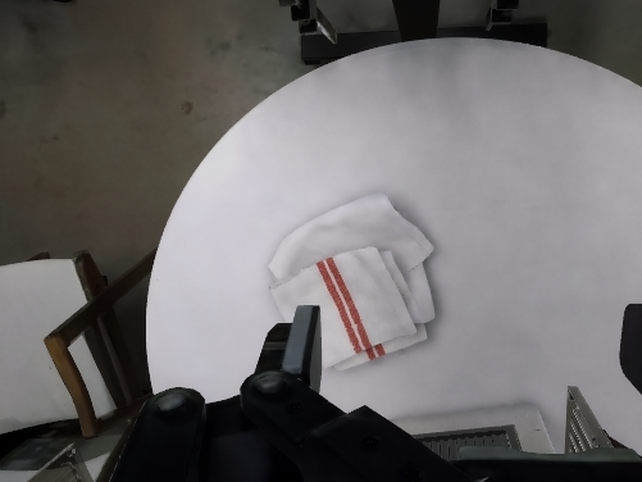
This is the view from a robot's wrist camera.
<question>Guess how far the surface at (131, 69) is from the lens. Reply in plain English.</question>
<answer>As far as I can tell, the surface at (131, 69) is 154.3 cm from the camera.</answer>
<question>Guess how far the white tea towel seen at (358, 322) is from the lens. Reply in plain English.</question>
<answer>As far as I can tell, the white tea towel seen at (358, 322) is 74.1 cm from the camera.</answer>
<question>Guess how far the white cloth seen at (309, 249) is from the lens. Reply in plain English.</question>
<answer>As far as I can tell, the white cloth seen at (309, 249) is 74.9 cm from the camera.</answer>
